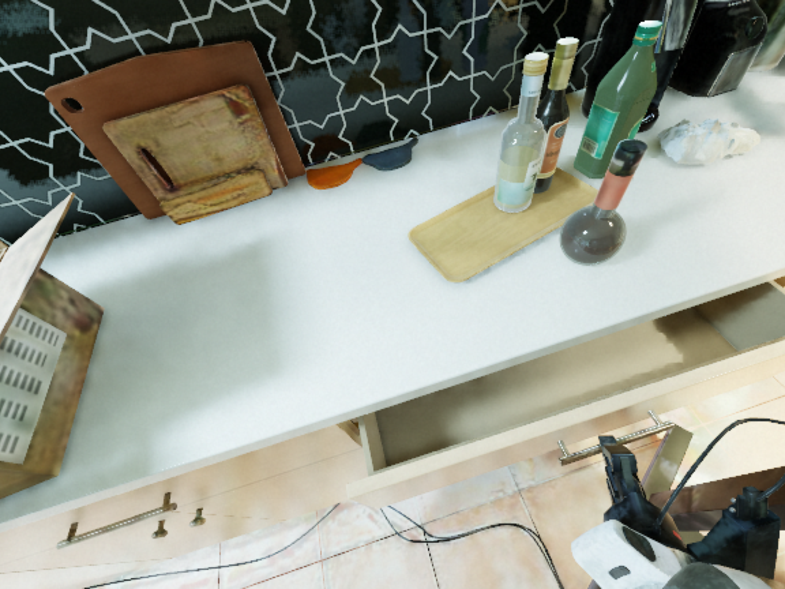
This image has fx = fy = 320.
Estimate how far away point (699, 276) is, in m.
0.491
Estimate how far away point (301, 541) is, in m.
1.144
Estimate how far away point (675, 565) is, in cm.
31.5
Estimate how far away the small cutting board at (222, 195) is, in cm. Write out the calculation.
Actual size ≈ 23.9 cm
Edge pixels: (166, 214), (268, 180)
Apparent size = √((268 - 166)² + (214 - 180)²) = 108 px
Depth = focal length × actual size / apparent size = 320 × 23.9 / 108 = 70.8 cm
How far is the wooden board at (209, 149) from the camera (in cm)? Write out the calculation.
Actual size ≈ 29.0 cm
Edge pixels: (135, 171), (268, 133)
Apparent size = √((268 - 135)² + (171 - 133)²) = 138 px
Depth = focal length × actual size / apparent size = 320 × 29.0 / 138 = 67.2 cm
